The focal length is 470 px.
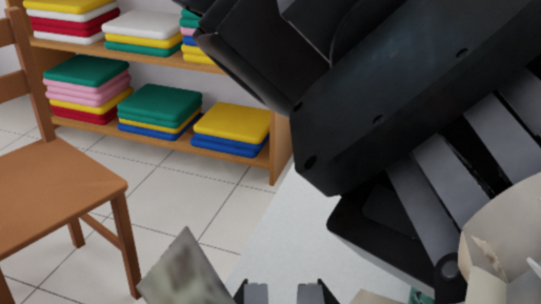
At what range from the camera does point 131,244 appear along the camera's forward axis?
137.6 cm

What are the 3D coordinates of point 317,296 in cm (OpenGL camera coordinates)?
(1.2, -3.6, -11.7)

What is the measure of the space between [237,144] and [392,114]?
188.8cm

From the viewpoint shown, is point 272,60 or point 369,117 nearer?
point 369,117

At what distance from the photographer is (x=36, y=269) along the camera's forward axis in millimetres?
1590

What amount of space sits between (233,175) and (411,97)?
1.974 m

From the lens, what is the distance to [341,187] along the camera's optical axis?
130mm

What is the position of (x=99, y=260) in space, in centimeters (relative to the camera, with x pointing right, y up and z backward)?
(-60.1, -38.1, -163.2)

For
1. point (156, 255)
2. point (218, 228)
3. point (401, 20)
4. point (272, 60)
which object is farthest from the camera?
point (218, 228)

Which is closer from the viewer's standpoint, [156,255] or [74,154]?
[74,154]

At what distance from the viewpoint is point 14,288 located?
151.9 centimetres

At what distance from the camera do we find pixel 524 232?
78 millimetres

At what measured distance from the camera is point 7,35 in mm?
1237

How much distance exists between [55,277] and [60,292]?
79mm

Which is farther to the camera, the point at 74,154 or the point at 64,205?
the point at 74,154

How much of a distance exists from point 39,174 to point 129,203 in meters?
0.629

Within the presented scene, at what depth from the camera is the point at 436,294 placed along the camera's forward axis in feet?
0.303

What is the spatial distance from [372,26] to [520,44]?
0.202 ft

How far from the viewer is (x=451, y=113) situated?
0.116 metres

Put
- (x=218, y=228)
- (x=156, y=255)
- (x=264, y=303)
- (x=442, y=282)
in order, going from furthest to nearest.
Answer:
(x=218, y=228)
(x=156, y=255)
(x=264, y=303)
(x=442, y=282)

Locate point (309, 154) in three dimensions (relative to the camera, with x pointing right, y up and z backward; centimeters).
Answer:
(1.1, -0.1, -13.4)

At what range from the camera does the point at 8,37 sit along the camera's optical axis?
4.071 ft

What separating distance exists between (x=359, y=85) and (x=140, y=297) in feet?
4.950
